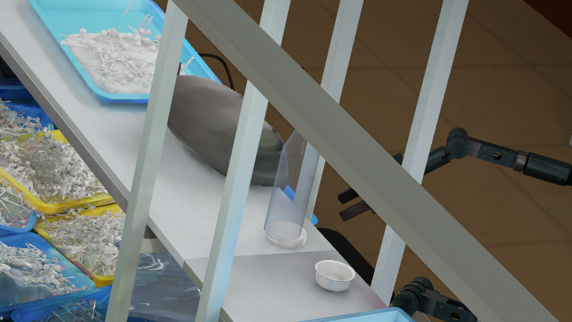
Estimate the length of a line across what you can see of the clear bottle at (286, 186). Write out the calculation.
True size ≈ 6.5 cm
Opposite edges: (274, 184), (310, 192)
Size in the image = √((310 − 274)² + (192 − 184)²) = 37 px
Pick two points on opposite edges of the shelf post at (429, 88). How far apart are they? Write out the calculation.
True size ≈ 3.9 cm
Opposite edges: (421, 86), (444, 92)
Size in the image = √((444 − 421)² + (92 − 86)²) = 24 px
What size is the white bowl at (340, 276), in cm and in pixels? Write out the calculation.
True size ≈ 6.6 cm
Opposite edges: (315, 275), (354, 275)
Size in the image = 354 − 315 = 39 px
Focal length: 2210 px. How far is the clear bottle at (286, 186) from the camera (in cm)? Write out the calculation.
Depth = focal length × true size / size in the image = 2210 × 6.5 / 37 = 388.2 cm
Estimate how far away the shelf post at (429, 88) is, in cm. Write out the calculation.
Depth = focal length × true size / size in the image = 2210 × 3.9 / 24 = 359.1 cm
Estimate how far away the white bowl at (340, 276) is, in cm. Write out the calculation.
Depth = focal length × true size / size in the image = 2210 × 6.6 / 39 = 374.0 cm
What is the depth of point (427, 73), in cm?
361.9
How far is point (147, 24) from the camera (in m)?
4.501
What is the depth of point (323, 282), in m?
3.740
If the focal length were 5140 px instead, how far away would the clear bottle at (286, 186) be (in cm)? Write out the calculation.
Depth = focal length × true size / size in the image = 5140 × 6.5 / 37 = 903.0 cm
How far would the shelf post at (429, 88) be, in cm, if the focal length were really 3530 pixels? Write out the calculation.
Depth = focal length × true size / size in the image = 3530 × 3.9 / 24 = 573.6 cm
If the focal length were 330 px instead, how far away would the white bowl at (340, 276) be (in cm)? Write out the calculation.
Depth = focal length × true size / size in the image = 330 × 6.6 / 39 = 55.8 cm
